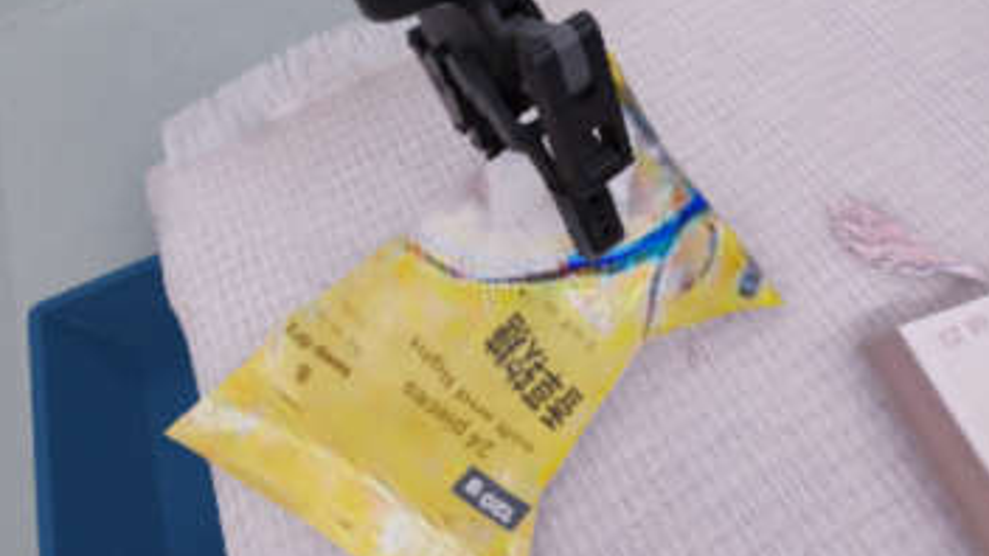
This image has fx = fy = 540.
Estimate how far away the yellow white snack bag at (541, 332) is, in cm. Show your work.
Real span: about 23.8 cm
Edge pixels: (326, 537), (694, 188)
Span in pixels = sqrt((694 - 326)^2 + (537 - 188)^2) = 507 px
Distance = focal length * real span / span in pixels = 540 * 23.8 / 507 = 25.3 cm
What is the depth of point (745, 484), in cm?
26.4
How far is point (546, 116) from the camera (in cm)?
17.4
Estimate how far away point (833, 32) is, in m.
0.38
